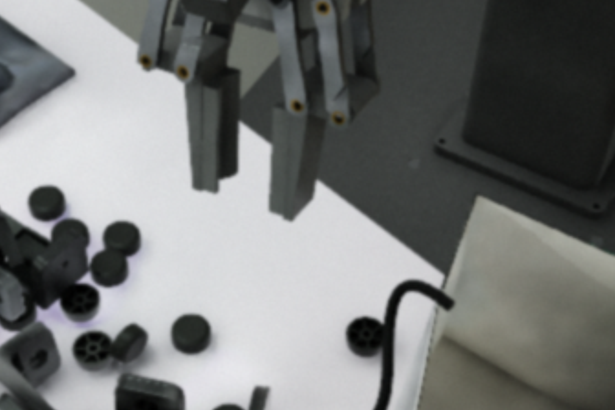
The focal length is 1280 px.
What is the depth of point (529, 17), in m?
1.10
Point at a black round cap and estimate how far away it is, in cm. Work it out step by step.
Position in the image: (183, 332)
Endpoints: (191, 312), (191, 355)
Size in the image = 355 − 312 = 43 px
Physical size ≈ 2.4 cm
Depth = focal length × physical size ÷ size in the image = 1280 × 2.4 ÷ 43 = 71.4 cm
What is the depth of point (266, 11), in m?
0.53
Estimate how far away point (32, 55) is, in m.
0.85
